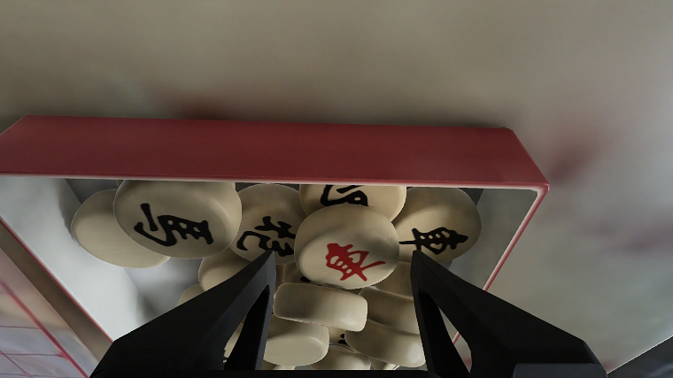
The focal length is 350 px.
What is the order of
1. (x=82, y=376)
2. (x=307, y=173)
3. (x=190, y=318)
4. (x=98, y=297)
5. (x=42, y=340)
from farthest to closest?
(x=82, y=376)
(x=42, y=340)
(x=98, y=297)
(x=307, y=173)
(x=190, y=318)

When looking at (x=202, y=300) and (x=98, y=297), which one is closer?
(x=202, y=300)

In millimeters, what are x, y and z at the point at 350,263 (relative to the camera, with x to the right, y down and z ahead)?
(6, 32, 148)

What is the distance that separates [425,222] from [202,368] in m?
0.107

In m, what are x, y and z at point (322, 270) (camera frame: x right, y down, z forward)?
(-0.006, 0.036, 0.152)

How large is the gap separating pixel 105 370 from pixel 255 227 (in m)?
0.091

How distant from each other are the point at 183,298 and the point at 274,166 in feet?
0.449

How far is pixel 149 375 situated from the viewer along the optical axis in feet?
0.219

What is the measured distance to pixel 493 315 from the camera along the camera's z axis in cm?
8.6

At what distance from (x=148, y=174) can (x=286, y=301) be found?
80 mm

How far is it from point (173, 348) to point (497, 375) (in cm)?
6.9

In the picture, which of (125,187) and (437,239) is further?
(437,239)

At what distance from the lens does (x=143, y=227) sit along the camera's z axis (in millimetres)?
133

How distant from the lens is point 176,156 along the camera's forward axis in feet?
0.401

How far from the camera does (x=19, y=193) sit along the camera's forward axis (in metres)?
0.136

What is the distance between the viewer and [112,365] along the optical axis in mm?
68

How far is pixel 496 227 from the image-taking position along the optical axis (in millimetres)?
150

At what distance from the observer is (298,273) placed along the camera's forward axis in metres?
0.181

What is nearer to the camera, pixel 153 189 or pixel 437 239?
pixel 153 189

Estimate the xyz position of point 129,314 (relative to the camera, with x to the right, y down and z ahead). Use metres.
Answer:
(-0.127, 0.077, 0.213)

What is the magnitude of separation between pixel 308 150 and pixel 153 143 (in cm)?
5.7

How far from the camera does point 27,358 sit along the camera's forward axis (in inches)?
11.52

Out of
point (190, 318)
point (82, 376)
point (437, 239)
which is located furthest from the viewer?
point (82, 376)
